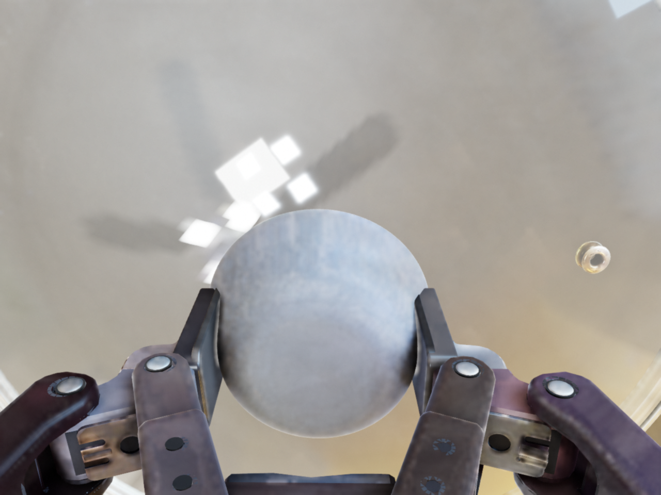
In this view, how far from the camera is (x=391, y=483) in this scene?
0.326 ft

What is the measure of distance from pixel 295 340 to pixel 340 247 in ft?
0.09

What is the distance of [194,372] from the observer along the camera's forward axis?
13.3 cm

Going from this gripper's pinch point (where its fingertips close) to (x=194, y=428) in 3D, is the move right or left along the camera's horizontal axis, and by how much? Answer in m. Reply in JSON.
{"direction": "left", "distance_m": 0.020}

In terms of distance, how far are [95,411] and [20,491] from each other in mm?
20

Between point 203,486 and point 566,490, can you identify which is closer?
point 203,486

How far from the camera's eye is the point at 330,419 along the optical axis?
0.15 meters

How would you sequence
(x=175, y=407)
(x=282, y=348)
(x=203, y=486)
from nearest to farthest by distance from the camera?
1. (x=203, y=486)
2. (x=175, y=407)
3. (x=282, y=348)

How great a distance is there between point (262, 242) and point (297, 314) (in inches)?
1.07

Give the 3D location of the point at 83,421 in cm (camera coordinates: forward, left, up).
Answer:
(11.7, 5.0, -3.5)

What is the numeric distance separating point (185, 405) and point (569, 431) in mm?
74

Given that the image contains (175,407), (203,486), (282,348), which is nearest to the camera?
(203,486)

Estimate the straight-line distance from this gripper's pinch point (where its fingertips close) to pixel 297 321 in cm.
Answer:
3.7

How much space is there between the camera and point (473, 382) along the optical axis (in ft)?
0.39

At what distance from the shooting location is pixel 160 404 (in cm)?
11.3

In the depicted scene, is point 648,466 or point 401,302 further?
point 401,302

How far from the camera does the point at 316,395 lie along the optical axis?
146 mm

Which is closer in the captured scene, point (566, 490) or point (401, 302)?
point (566, 490)

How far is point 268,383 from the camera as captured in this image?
144mm

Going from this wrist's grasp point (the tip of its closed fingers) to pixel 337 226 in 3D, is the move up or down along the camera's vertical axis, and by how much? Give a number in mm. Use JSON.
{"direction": "up", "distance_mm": 25}

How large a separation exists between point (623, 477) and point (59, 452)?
0.354ft

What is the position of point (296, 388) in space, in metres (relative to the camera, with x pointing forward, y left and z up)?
(0.145, 0.009, -0.036)

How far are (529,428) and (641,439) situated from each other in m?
0.02

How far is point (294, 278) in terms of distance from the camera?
0.455 feet

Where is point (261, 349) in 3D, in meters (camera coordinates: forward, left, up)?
(0.140, 0.017, -0.025)

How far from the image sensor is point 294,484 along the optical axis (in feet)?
0.33

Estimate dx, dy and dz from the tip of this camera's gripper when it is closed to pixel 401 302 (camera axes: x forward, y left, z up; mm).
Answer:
(-28, -21, 5)
